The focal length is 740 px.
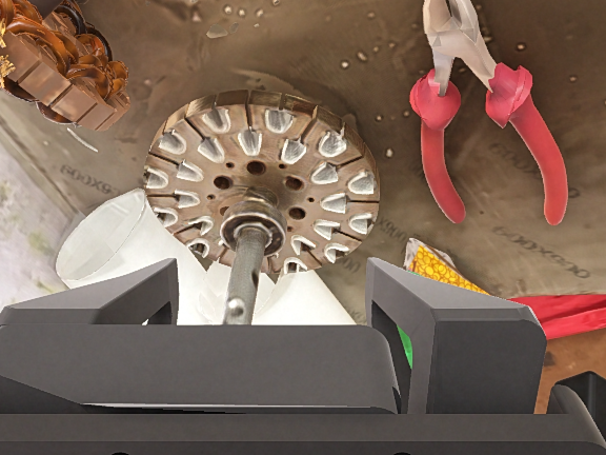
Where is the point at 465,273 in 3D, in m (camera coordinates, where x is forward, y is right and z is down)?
(0.525, 0.114, 0.032)

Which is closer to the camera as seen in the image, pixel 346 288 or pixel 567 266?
pixel 567 266

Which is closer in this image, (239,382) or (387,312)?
(239,382)

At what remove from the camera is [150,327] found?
0.416 ft

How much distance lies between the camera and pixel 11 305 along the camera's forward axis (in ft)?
0.439

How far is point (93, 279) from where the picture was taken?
0.464 m

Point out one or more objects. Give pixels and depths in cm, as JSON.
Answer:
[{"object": "red-handled cutting pliers", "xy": [430, 97], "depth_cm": 37.9}, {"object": "brown slotted motor disc", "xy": [247, 153], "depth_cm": 39.8}]

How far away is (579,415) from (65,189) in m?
0.456

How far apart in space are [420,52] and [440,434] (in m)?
0.312

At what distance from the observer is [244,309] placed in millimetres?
367

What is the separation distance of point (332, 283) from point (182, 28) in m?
0.230

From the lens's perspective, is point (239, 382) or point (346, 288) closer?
point (239, 382)

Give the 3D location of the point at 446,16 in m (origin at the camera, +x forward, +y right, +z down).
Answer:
(0.347, 0.067, -0.098)

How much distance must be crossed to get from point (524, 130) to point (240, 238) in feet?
0.518

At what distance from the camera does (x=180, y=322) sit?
0.500m

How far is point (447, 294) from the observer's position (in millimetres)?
148

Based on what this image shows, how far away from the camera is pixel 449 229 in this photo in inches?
19.41

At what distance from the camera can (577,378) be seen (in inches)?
12.60
